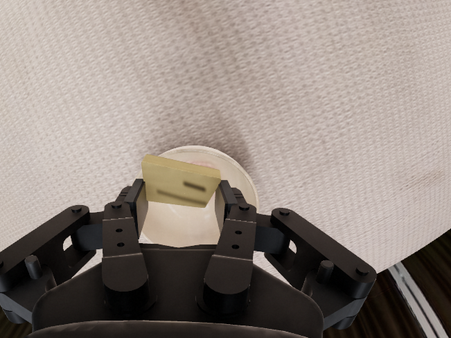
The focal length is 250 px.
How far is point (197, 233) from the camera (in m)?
0.266
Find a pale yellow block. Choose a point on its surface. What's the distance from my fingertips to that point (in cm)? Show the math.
Where the fingertips would meet: pixel (181, 197), depth ≈ 15.5 cm
Pale yellow block: pixel (188, 181), depth ≈ 14.7 cm
Ahead = object depth - fingertip depth = 14.7 - 15.5 = -0.8 cm
Right of the fingertips ≈ 0.5 cm
Down from the fingertips ≈ -1.0 cm
Straight-line distance = √(ahead² + right² + down²) = √((-0.8)² + 0.5² + (-1.0)²) = 1.4 cm
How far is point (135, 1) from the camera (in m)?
0.209
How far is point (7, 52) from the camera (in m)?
0.235
